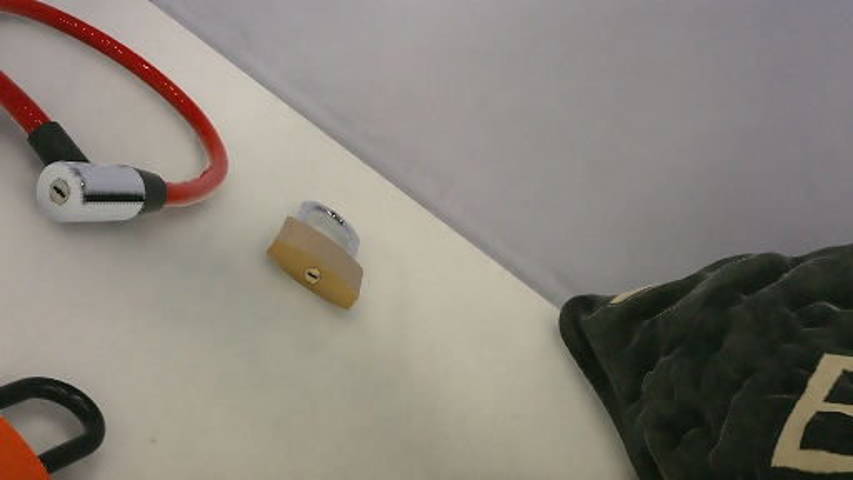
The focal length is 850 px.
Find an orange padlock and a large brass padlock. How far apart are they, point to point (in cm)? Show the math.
Orange padlock: at (65, 452), depth ~ 24.3 cm
Large brass padlock: at (300, 252), depth ~ 47.4 cm
Difference across the image ~ 6.3 cm
Depth difference = 47.4 - 24.3 = 23.1 cm
Total distance = sqrt(difference across the image**2 + depth difference**2) = sqrt(6.3**2 + 23.1**2) = 23.9 cm
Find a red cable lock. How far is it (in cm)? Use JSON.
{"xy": [97, 190], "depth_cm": 36.3}
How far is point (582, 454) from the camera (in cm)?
56.3
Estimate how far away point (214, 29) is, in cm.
77.1
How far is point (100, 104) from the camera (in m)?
0.501
